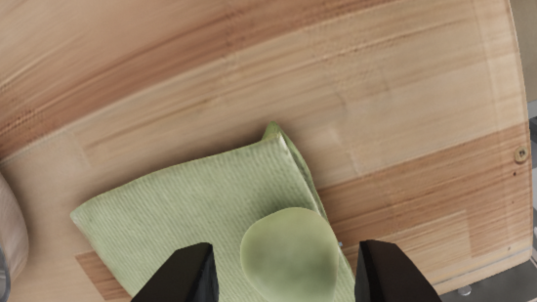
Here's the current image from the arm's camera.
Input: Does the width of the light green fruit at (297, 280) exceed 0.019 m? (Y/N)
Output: Y
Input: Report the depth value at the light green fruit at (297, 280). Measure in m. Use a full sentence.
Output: In camera coordinates, the light green fruit at (297, 280) has a depth of 0.113 m.
